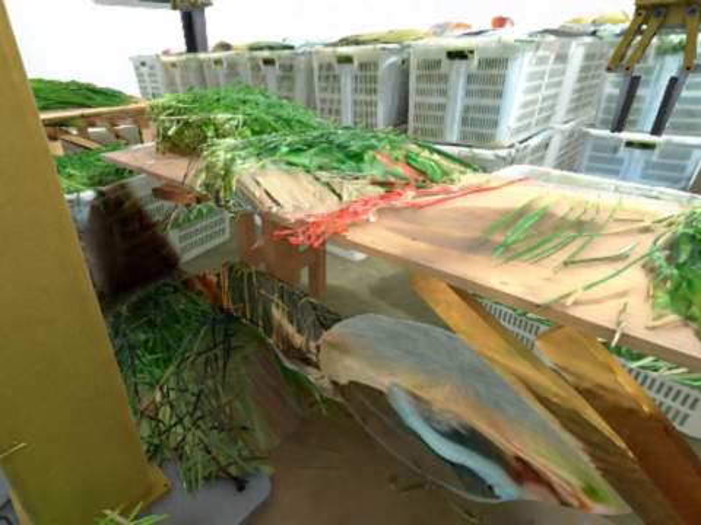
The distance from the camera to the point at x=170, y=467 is 67.3 cm.
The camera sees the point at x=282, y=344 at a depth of 100.9 cm.
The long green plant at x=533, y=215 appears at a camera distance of 62.7 cm.
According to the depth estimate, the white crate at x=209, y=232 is 150.0 cm from the camera.
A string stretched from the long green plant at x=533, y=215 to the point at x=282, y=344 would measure 65.2 cm.
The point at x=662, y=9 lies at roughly 50.1 cm from the camera.
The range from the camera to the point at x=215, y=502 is 62.7 cm.
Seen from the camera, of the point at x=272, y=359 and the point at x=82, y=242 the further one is the point at x=82, y=242.
